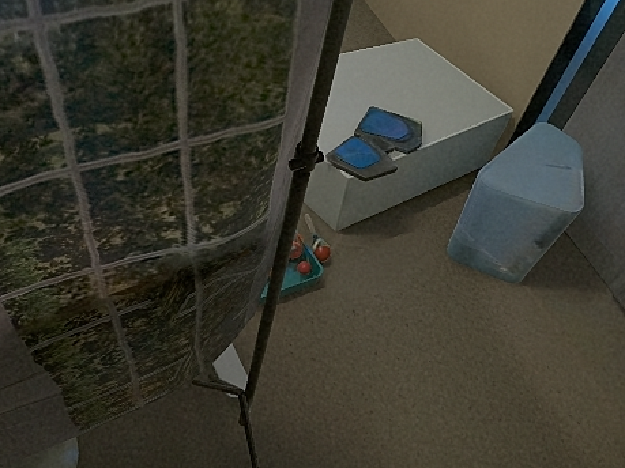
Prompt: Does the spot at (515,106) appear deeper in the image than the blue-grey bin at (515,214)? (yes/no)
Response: yes

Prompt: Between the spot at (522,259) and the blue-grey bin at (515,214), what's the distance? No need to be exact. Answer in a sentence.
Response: In the real scene, the spot at (522,259) and the blue-grey bin at (515,214) are separated by 0.2 metres, point to point.

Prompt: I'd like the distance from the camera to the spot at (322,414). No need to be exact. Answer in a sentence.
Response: Seen from the camera, the spot at (322,414) lies at a depth of 1.8 metres.

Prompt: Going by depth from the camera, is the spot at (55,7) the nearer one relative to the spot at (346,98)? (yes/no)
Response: yes

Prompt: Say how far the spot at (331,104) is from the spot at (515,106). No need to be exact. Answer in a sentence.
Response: The distance separating the spot at (331,104) and the spot at (515,106) is roughly 0.6 metres.

